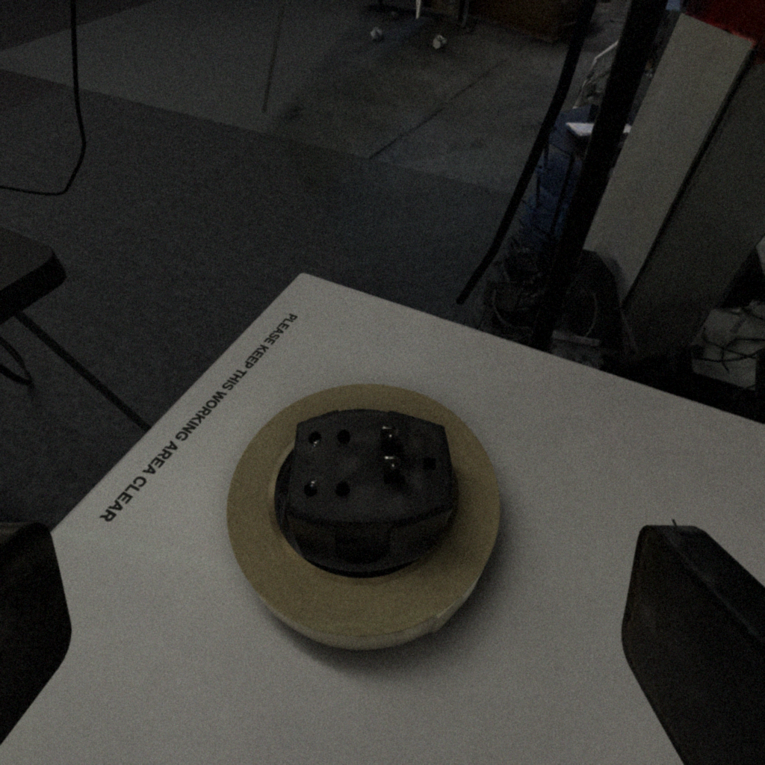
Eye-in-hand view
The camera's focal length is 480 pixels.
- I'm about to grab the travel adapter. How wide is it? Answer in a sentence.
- It measures about 6.0 centimeters.
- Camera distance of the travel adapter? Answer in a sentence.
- It's 17.8 centimeters away.
